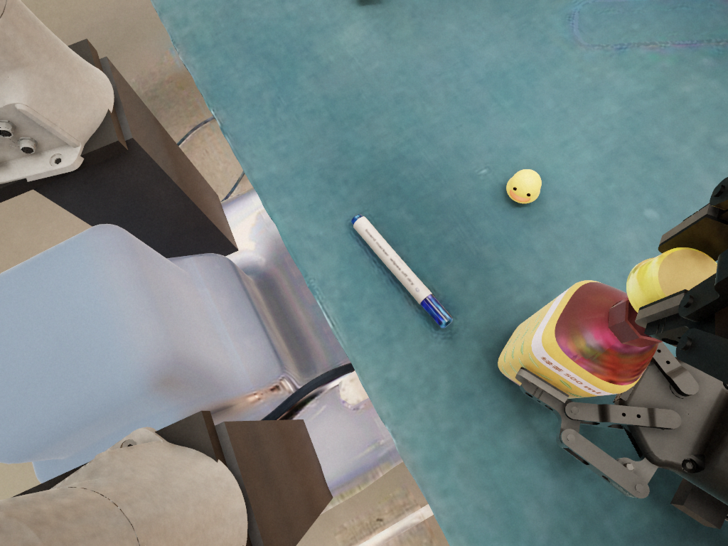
the yellow duck at (527, 193) further than 66 centimeters from cam
(Y/N)
=> N
The spot at pixel (642, 303) and the white marker pen at (375, 237): which is further from the camera?
=> I think the white marker pen at (375, 237).
For my depth test, please say which of the spot at pixel (124, 517) and the spot at pixel (222, 513) is the farther object.
=> The spot at pixel (222, 513), I'd say.
